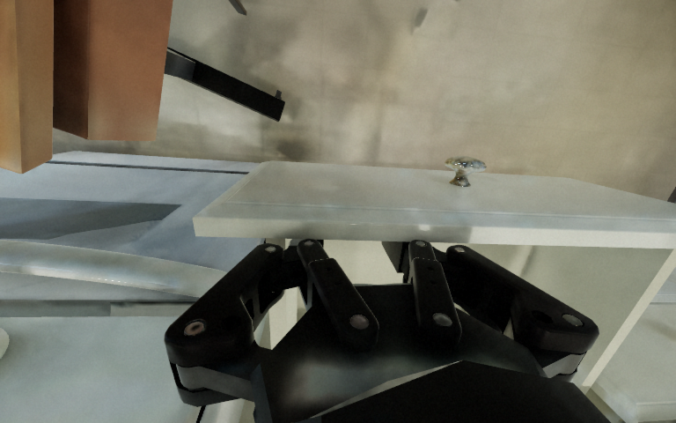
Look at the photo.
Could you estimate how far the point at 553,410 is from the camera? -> 1.3 inches.
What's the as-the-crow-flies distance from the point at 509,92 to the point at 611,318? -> 39.1 inches.
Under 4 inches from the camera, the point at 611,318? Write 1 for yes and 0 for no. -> 0
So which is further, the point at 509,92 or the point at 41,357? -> The point at 509,92.
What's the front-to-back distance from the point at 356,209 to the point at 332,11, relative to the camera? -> 25.4 inches.
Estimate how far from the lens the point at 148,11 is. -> 5.6 inches.
